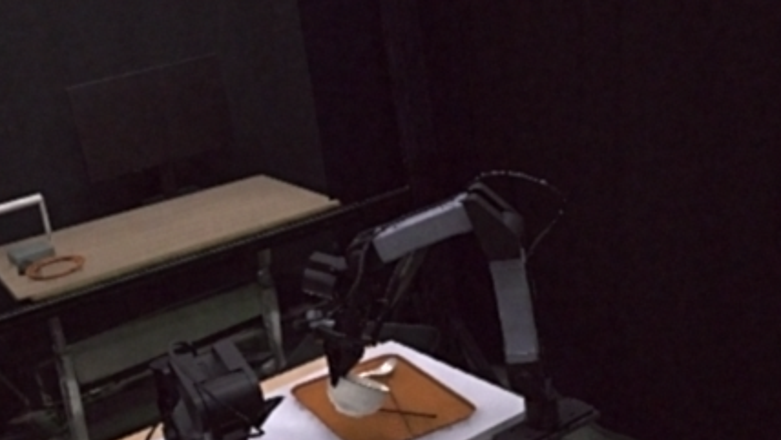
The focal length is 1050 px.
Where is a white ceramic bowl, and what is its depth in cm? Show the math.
Location: (356, 400)
Opposite edges: (328, 387), (383, 405)
Apparent size = sqrt((383 - 328)**2 + (405 - 387)**2) = 58 px
True size ~ 10.6 cm
Distance = focal length * true size / apparent size = 1050 * 10.6 / 58 = 191.9 cm
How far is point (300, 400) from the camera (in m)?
2.171
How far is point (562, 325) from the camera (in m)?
3.077
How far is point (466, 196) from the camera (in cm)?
177.1
